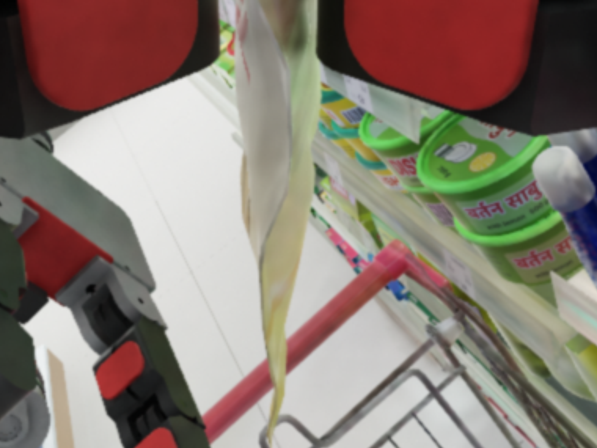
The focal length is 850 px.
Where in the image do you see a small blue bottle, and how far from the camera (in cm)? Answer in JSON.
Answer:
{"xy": [591, 231], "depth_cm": 47.6}

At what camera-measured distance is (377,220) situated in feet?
4.318

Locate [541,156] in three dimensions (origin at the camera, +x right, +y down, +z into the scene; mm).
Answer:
(132, -37, 470)

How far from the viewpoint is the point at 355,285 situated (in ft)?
2.811

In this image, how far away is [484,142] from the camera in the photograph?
2.324ft

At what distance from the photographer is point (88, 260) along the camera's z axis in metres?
0.557

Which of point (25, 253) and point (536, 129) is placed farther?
point (25, 253)

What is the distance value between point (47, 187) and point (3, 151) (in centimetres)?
3.8

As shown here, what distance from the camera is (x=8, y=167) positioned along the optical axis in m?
0.535

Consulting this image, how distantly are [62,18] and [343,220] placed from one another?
57.46 inches

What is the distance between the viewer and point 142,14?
0.120 metres

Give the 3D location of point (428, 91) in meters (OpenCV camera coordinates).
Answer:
(0.019, -0.019, 0.123)

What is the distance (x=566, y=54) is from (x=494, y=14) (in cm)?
1.1

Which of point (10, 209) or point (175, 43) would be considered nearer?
point (175, 43)

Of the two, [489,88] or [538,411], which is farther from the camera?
[538,411]

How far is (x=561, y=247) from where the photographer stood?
710 mm

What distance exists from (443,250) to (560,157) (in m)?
0.363

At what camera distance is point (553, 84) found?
0.115m
